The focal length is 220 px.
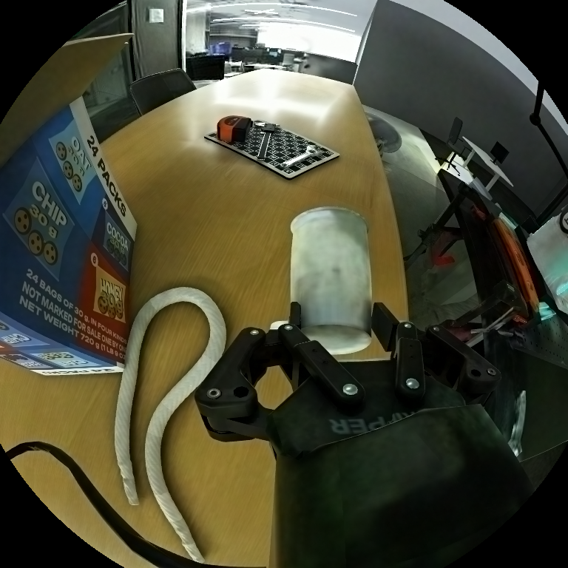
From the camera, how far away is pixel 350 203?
39.6cm

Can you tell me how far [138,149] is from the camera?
0.44 meters

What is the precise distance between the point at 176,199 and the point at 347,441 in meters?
0.41

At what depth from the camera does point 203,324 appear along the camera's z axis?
24.9 centimetres

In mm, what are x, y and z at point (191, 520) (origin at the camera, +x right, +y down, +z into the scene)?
(-101, 256, 129)

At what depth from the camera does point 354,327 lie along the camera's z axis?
13.7 cm

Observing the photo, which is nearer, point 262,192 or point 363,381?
point 363,381

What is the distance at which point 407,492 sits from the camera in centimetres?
2.2

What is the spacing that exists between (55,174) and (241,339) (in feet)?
0.67

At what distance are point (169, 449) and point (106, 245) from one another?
23.7 cm

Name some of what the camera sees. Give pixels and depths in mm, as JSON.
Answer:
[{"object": "orange bar", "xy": [515, 267], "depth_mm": 214}, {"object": "callipers", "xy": [266, 132], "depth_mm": 495}, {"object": "tape measure", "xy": [230, 125], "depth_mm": 430}, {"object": "cup", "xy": [345, 316], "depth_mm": 139}]

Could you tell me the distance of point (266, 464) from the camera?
0.18m

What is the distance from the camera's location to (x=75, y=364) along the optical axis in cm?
14.9

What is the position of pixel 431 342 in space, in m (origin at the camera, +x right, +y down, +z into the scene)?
(0.087, 0.035, 0.110)

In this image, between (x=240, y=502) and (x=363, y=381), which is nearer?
(x=363, y=381)

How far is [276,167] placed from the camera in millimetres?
415

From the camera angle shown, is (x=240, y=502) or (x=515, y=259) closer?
(x=240, y=502)

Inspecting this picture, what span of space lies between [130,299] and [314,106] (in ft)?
3.18
